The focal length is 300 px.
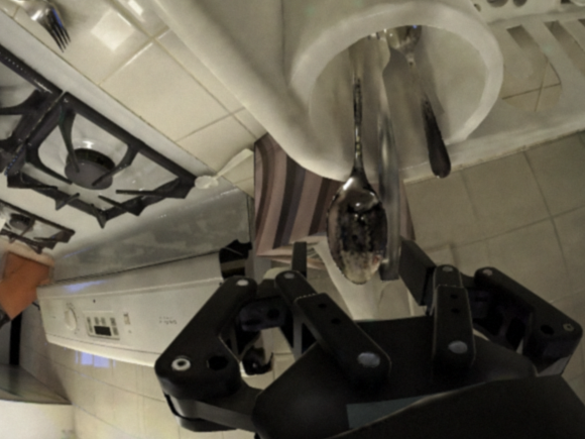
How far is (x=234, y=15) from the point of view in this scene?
0.297ft

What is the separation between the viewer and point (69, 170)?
344mm

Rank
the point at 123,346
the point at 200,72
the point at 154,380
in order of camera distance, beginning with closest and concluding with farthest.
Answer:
1. the point at 200,72
2. the point at 123,346
3. the point at 154,380

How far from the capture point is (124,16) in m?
0.164

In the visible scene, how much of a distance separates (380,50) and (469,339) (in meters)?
0.176

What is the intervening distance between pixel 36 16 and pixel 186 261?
0.330 metres

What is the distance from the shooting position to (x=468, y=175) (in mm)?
386

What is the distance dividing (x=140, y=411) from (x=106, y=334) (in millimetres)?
202

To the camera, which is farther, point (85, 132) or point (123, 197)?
point (123, 197)

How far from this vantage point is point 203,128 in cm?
29.5

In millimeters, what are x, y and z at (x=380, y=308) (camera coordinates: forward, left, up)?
(388, -119, -122)

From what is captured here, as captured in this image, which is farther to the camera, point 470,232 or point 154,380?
point 154,380

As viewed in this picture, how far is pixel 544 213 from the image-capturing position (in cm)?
31.4

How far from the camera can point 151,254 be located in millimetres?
509

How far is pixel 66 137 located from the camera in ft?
0.827

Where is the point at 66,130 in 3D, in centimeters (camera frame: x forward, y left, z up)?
(24.6, 24.0, 8.8)

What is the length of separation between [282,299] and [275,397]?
0.048 metres
